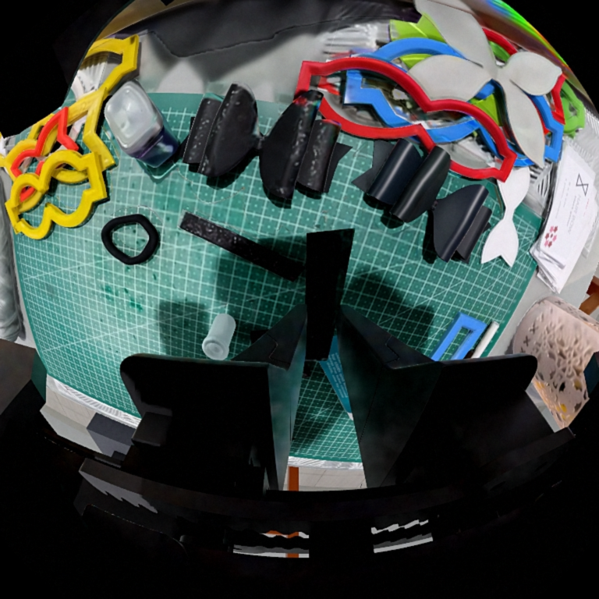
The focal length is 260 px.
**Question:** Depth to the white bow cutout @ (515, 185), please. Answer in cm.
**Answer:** 12.5 centimeters

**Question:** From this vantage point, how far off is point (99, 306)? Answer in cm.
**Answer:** 16.9 centimeters

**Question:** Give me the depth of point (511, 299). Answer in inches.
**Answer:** 6.6 inches

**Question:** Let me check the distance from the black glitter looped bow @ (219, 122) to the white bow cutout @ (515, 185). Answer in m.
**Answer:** 0.188 meters

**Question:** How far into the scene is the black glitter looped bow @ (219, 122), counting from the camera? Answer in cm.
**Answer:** 10.2 centimeters

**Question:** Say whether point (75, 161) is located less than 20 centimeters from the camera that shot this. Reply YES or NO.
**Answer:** YES

